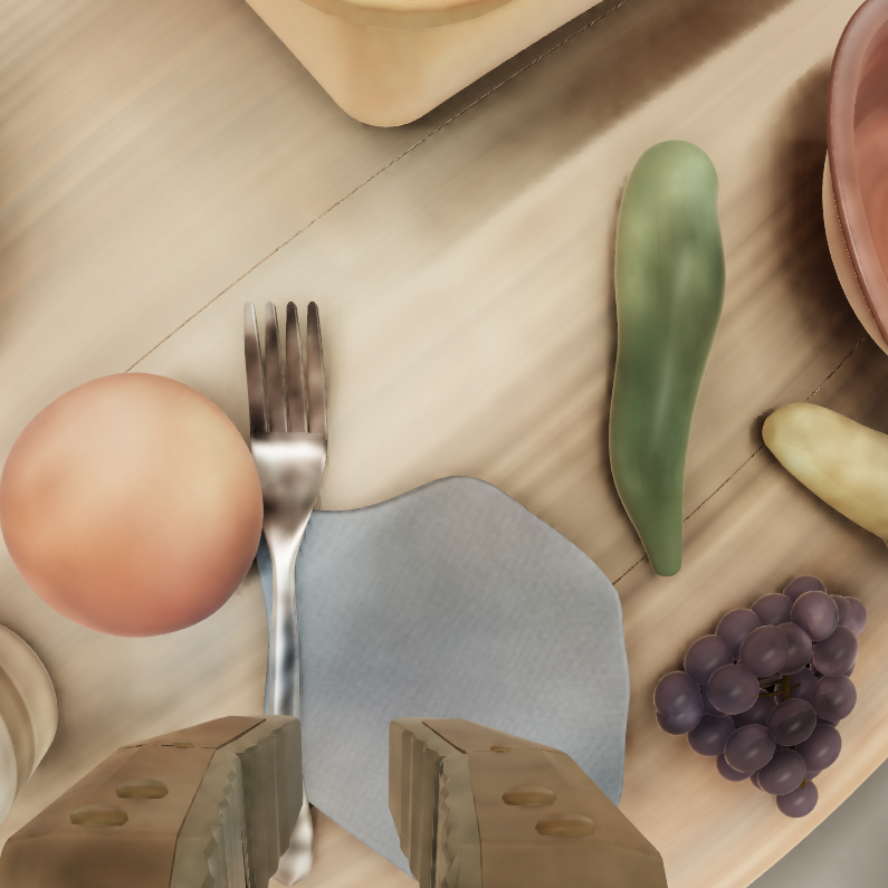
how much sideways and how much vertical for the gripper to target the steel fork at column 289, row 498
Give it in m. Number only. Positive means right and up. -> -0.02, 0.05
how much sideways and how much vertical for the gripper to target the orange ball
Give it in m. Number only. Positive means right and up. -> -0.05, 0.05
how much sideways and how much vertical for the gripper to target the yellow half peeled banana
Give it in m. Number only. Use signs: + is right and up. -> 0.16, 0.05
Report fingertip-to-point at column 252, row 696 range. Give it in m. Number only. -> 0.09
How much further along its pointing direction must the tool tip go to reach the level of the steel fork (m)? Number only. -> 0.08
